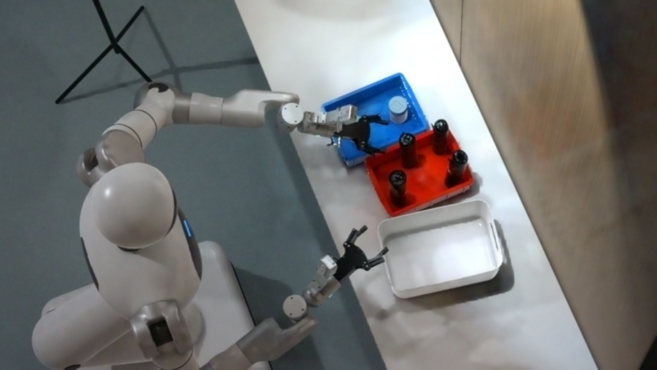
Tell me if the white box located at (x=444, y=262) is nearer to the camera than 2 m.
a) Yes
b) No
b) No
Let me know the depth of the surface at (x=491, y=29).
a) 4.08 m
b) 7.59 m
c) 14.14 m
d) 26.32 m
a) 4.08 m
How far away from the viewer does the surface at (x=531, y=349) sit?
a) 4.40 m
b) 7.37 m
c) 12.35 m
d) 20.69 m
a) 4.40 m
How far from the surface at (x=531, y=349) is the white box located at (x=444, y=262)?
a) 0.32 m
b) 0.53 m
a) 0.32 m
Tell me the distance from the viewpoint to the surface at (x=187, y=362).
a) 4.03 m
b) 1.12 m
c) 2.63 m
d) 1.72 m
a) 4.03 m
Depth ordering question: the surface at (x=283, y=145) in front of the surface at (x=479, y=145) relative to the camera?
a) Yes
b) No
b) No
The surface at (x=491, y=29) is how far from the surface at (x=479, y=145)?
a) 0.95 m
b) 0.57 m
b) 0.57 m
The surface at (x=283, y=145) from the surface at (x=187, y=362), distance?
a) 1.41 m
b) 0.72 m
a) 1.41 m
